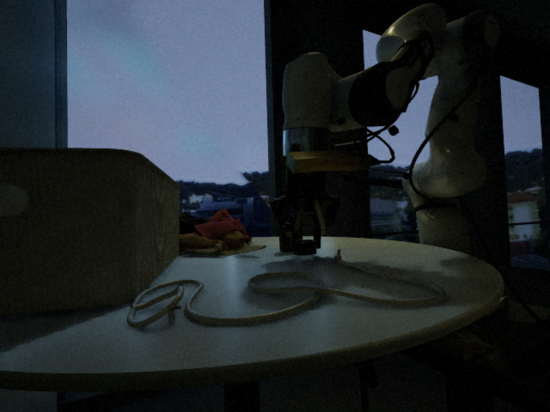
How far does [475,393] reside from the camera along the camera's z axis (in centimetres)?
47.5

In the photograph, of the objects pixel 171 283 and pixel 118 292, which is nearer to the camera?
pixel 118 292

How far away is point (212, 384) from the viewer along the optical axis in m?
0.15

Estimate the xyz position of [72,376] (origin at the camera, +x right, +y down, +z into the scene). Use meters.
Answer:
(-0.116, 0.098, 0.155)

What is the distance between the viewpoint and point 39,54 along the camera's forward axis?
1.37 metres

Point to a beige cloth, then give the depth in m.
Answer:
(233,251), 0.649 m

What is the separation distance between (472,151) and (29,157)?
0.78m

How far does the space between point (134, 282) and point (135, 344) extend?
4.26 inches

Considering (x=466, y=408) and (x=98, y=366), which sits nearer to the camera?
(x=98, y=366)

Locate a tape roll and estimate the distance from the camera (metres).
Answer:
(309, 249), 0.519 metres

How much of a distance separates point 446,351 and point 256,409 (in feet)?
1.34

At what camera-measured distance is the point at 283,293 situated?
0.30 metres

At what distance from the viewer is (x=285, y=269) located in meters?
0.43

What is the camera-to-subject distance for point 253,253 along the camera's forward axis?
0.61 meters

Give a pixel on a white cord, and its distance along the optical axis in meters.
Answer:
(193, 313), 0.231 meters

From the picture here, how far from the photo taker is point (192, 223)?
70.1cm

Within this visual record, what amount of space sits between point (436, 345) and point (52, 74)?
2.17 metres

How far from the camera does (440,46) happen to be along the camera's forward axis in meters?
0.65

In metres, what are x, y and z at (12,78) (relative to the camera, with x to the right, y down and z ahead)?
(-1.065, -0.518, 1.098)
